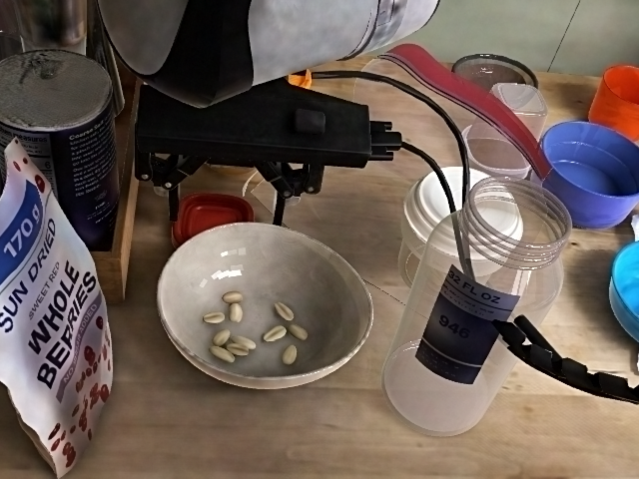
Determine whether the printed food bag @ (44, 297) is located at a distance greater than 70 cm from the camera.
No.

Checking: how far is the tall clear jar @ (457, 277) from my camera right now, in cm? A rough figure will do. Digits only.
44

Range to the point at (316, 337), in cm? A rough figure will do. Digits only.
59

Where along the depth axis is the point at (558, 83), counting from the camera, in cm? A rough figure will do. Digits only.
89

